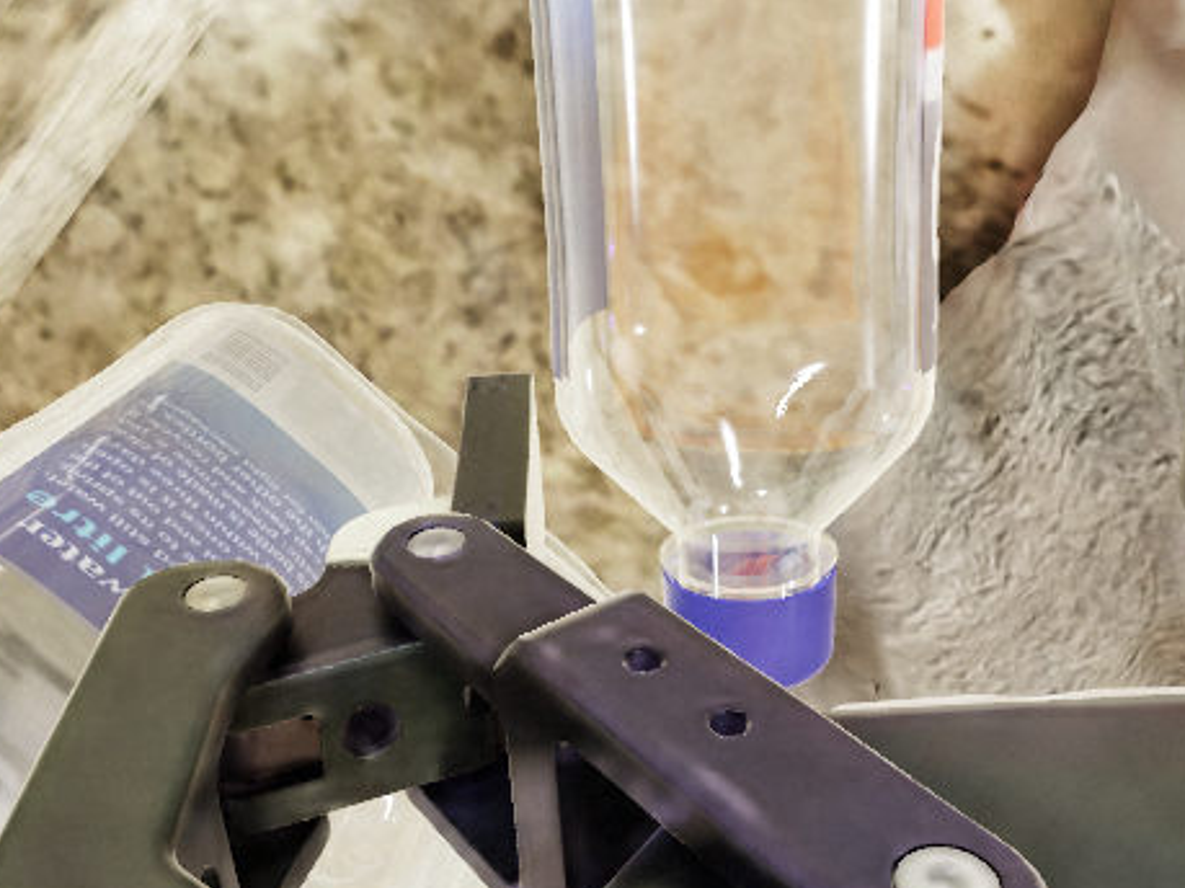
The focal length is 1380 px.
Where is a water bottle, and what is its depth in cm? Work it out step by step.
Pixel: (737, 396)
Endpoints: (542, 185), (939, 185)
Apparent size = 939 − 542 = 397 px
True size ≈ 5.8 cm
Depth = focal length × true size / apparent size = 1380 × 5.8 / 397 = 20.2 cm
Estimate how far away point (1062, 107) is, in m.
0.243
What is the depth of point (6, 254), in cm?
25.8
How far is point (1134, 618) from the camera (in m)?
0.256
